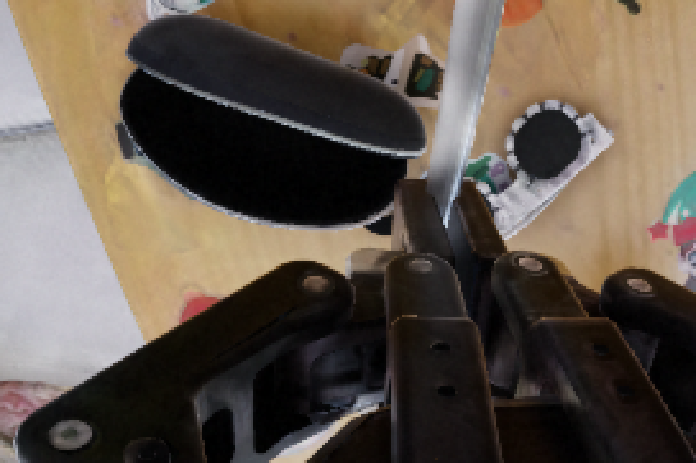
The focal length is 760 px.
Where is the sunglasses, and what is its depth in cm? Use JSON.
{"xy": [546, 134], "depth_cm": 37.2}
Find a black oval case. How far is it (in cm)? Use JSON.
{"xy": [318, 121], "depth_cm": 33.2}
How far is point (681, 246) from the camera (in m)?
0.398
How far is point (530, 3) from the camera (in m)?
0.348
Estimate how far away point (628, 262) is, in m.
0.413
